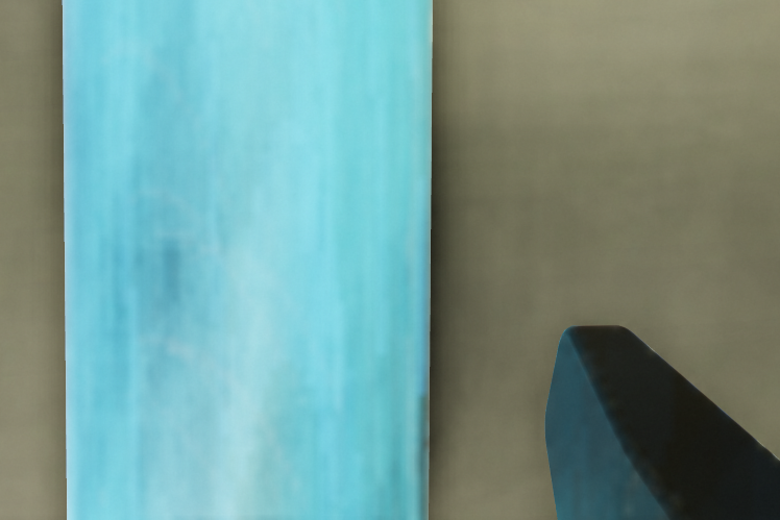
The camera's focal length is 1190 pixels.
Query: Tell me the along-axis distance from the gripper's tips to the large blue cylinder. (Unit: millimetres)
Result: ~8 mm
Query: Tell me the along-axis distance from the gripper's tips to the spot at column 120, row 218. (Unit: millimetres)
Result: ~15 mm
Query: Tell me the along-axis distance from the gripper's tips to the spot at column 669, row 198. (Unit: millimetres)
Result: ~40 mm
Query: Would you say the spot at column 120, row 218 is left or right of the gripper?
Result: Left
